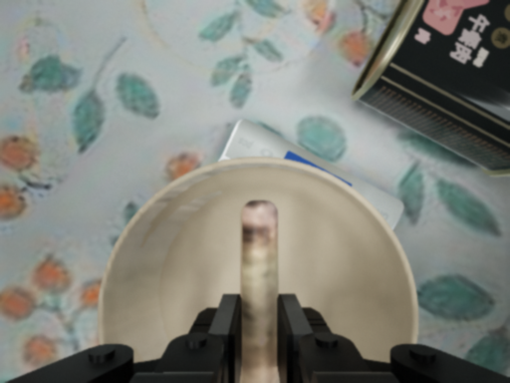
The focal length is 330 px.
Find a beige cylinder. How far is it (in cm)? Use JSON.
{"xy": [261, 287], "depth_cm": 10.4}
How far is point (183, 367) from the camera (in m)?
0.062
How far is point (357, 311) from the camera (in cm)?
15.1
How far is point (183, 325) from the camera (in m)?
0.158
